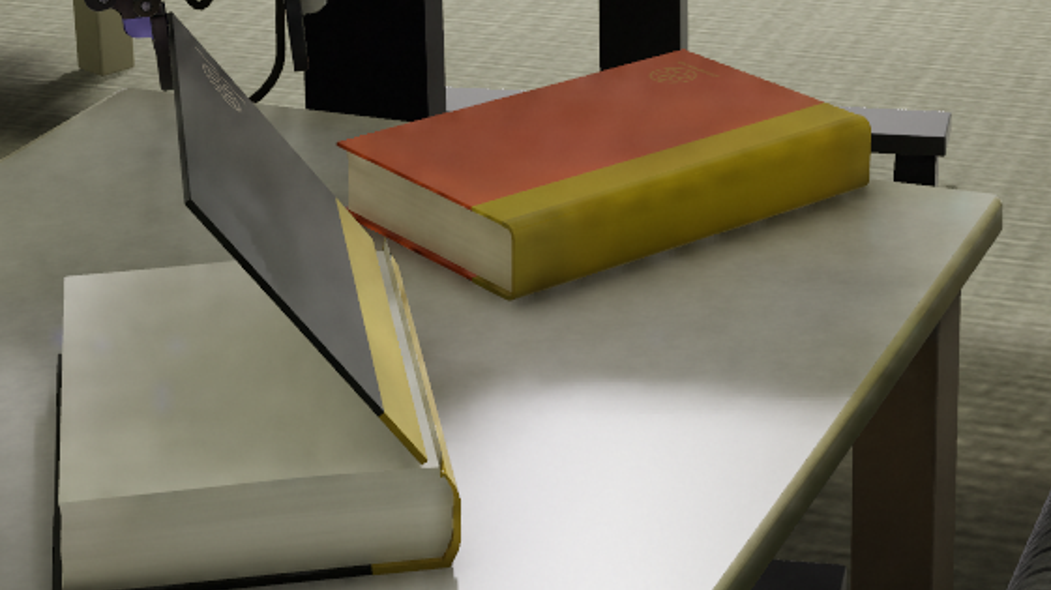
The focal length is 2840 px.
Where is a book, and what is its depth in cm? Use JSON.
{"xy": [274, 439], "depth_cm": 117.3}
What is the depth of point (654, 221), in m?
1.464
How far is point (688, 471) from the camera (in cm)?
124.5
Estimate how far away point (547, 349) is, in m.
1.367
